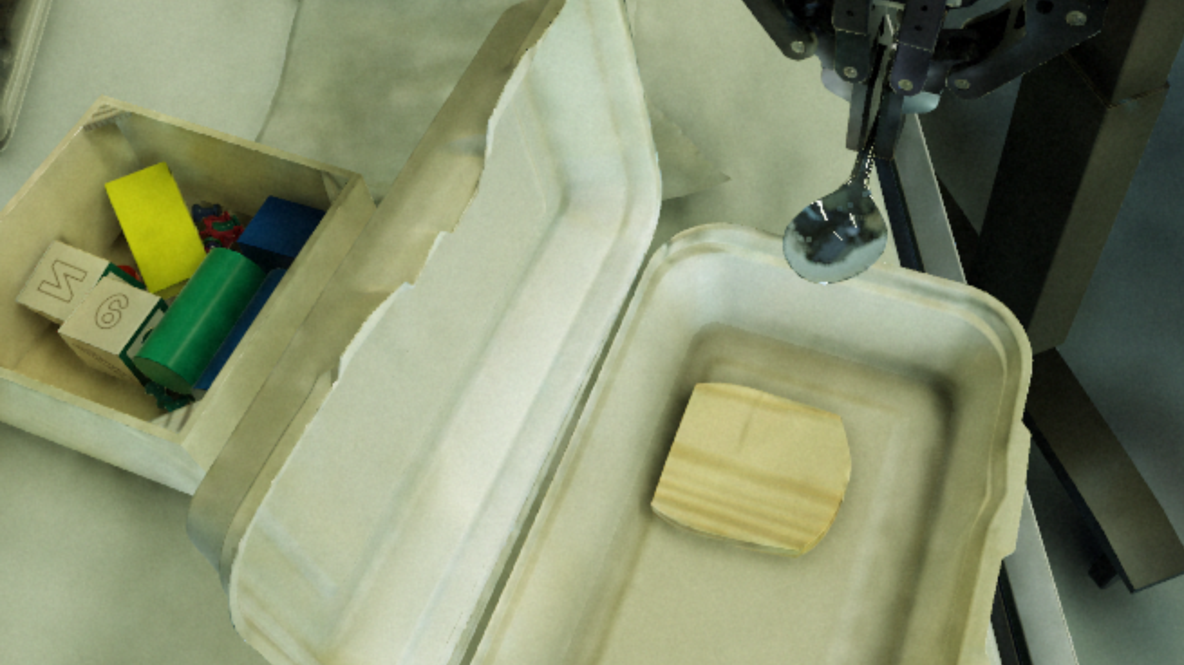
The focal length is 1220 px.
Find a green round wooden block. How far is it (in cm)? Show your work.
Pixel: (217, 302)
Edges: (157, 382), (242, 254)
Size in pixels = sqrt((242 - 157)^2 + (382 - 254)^2) = 154 px
Real size: about 6.1 cm
Depth = focal length * real size / size in pixels = 1220 * 6.1 / 154 = 48.3 cm
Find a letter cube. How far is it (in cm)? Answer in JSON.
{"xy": [56, 288], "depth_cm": 50.8}
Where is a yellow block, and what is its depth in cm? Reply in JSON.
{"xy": [145, 221], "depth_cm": 53.5}
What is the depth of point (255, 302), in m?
0.51
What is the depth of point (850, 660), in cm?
44.4
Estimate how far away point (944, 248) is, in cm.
60.9
